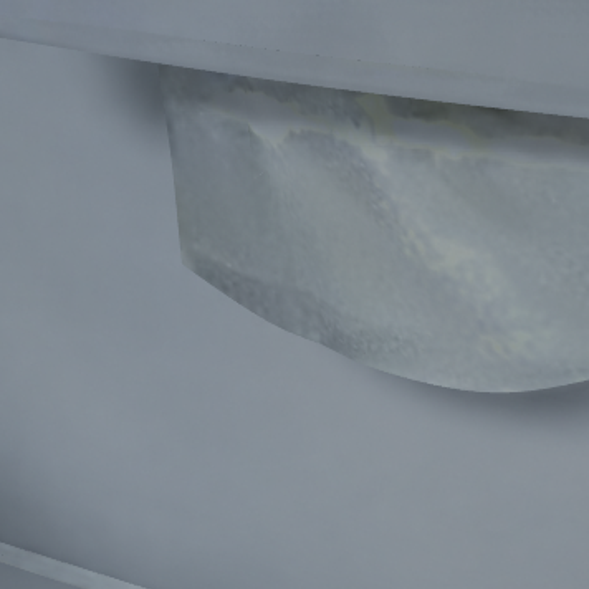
In this image, the depth of the surface at (282, 303) is roughly thirty-two centimetres.
In this photo, of the surface at (43, 399) and the surface at (159, 199), the one closer to the camera is the surface at (159, 199).
Of the surface at (119, 439) and the surface at (503, 407), the one in front from the camera's view is the surface at (503, 407).
The 3D distance between the surface at (159, 335) and the surface at (280, 565) comes to ten centimetres.
The distance from the camera to the surface at (280, 565) is forty-seven centimetres.
